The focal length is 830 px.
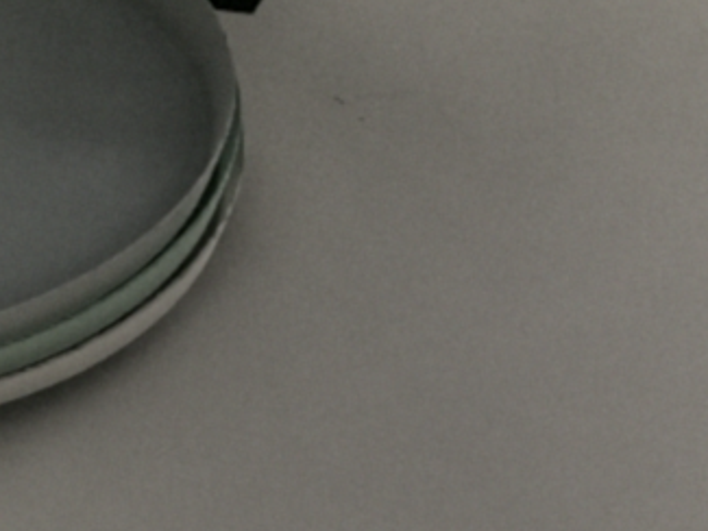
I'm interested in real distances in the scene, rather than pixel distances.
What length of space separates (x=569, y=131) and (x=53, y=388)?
0.688 ft

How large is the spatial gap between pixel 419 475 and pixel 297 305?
6.7 centimetres

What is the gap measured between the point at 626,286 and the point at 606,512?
0.287ft

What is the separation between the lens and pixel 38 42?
0.922 feet

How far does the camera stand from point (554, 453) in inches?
9.23

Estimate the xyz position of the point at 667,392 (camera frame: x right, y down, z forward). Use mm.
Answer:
(100, 41, 252)

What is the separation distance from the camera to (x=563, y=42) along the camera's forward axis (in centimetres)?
36.6

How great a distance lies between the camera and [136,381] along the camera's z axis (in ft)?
0.782

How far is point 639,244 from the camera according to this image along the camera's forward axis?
293 millimetres

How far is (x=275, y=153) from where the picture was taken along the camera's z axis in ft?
0.990

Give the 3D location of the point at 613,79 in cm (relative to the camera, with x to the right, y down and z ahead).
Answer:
(11.2, -8.0, 35.4)

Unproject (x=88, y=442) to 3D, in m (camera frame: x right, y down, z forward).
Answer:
(-0.069, 0.047, 0.225)

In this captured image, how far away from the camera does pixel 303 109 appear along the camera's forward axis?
1.043ft

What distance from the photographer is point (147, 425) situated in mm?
230

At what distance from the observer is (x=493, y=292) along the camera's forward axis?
27.1cm

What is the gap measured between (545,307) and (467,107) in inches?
3.88
